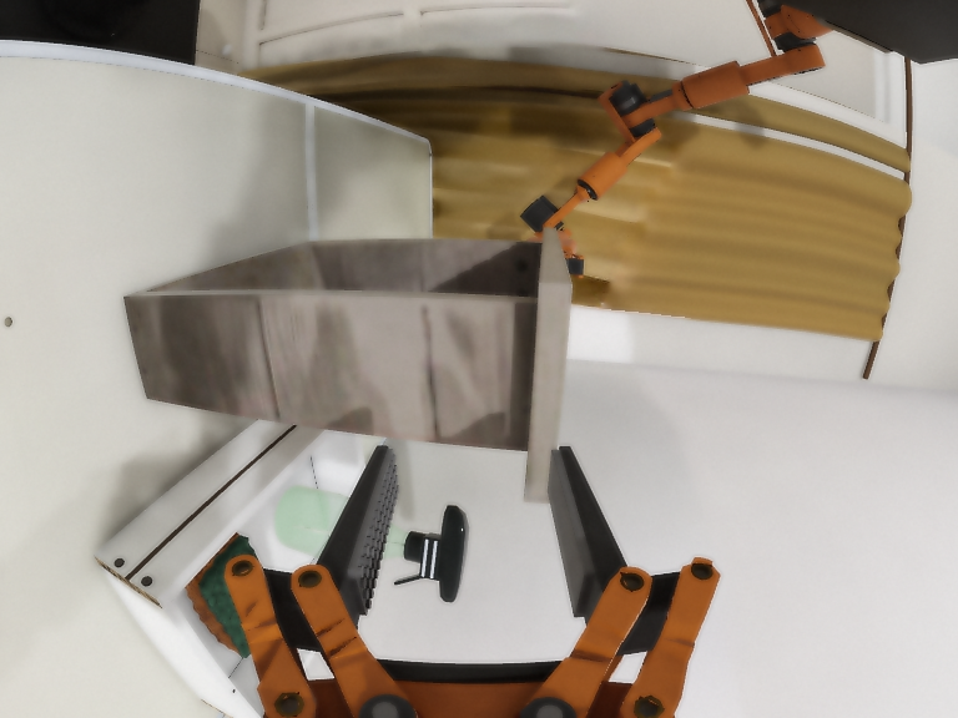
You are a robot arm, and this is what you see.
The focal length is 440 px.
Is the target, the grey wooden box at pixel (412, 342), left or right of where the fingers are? left
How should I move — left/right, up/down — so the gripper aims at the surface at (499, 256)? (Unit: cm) 2 centimeters right; 4 centimeters up
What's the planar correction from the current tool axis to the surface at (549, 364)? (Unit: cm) 3 centimeters right; 3 centimeters up
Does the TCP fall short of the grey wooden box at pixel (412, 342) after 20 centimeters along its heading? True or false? false
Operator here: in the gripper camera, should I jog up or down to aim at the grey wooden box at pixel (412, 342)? up
